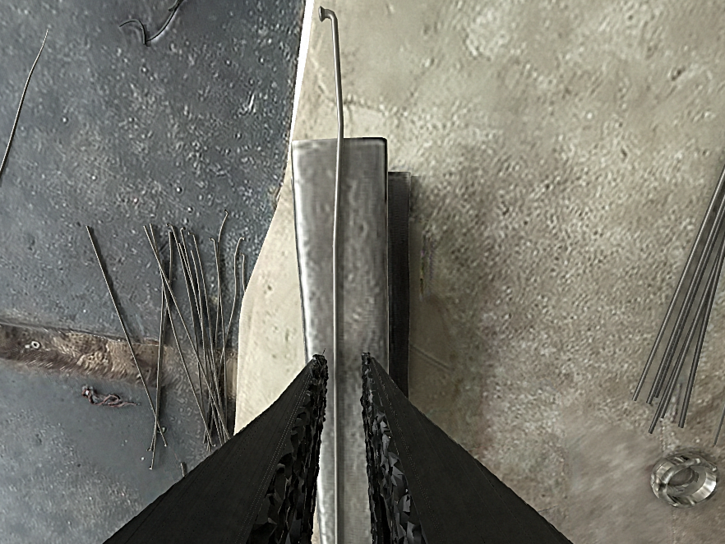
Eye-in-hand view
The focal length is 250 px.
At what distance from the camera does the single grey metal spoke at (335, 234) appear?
approximately 90 mm
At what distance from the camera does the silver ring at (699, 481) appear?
approximately 179 mm
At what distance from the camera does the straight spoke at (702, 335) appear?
approximately 159 mm
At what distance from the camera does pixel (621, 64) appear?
approximately 138 mm
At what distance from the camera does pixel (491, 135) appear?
approximately 142 mm
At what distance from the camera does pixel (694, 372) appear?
approximately 163 mm
